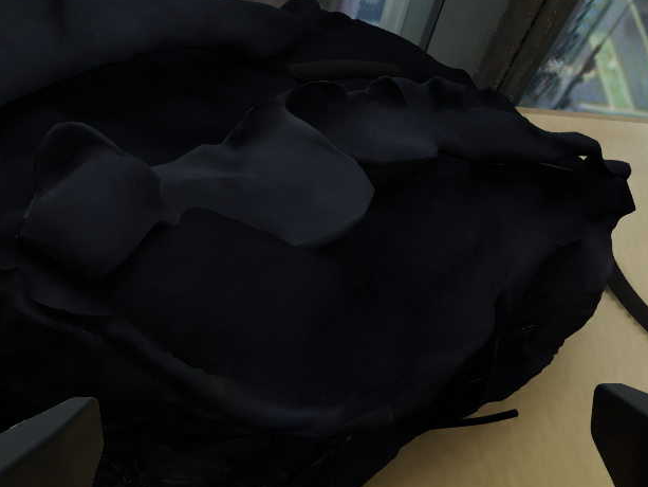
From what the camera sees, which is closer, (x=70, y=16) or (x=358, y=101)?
(x=70, y=16)

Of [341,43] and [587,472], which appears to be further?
[341,43]

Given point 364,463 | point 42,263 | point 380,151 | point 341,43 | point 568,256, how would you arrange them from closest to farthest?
point 42,263 → point 380,151 → point 364,463 → point 568,256 → point 341,43

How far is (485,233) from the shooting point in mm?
360

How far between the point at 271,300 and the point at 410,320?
3.72 inches

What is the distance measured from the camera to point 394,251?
28.3 cm

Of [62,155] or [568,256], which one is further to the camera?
[568,256]

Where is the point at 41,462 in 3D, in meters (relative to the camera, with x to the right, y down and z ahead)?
(-0.040, 0.031, 0.085)

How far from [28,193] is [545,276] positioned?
1.013ft

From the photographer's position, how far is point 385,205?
30.2 centimetres

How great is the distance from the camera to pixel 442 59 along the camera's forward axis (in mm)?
714

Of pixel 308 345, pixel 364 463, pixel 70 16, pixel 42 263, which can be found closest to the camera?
pixel 42 263

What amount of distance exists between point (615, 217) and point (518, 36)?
22.3 cm

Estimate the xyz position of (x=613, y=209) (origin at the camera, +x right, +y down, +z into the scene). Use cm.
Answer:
(20.1, -2.4, 42.2)

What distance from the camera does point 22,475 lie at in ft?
0.26

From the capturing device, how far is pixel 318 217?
223 mm

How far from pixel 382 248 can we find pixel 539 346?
166 millimetres

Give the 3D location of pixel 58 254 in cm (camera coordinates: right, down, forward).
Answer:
(-7.3, 0.3, 16.6)

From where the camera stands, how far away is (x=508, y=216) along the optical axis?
1.256 ft

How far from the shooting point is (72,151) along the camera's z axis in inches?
7.31

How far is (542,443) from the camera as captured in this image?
1.365ft

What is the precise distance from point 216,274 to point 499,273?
0.20 metres

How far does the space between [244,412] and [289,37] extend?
0.34m
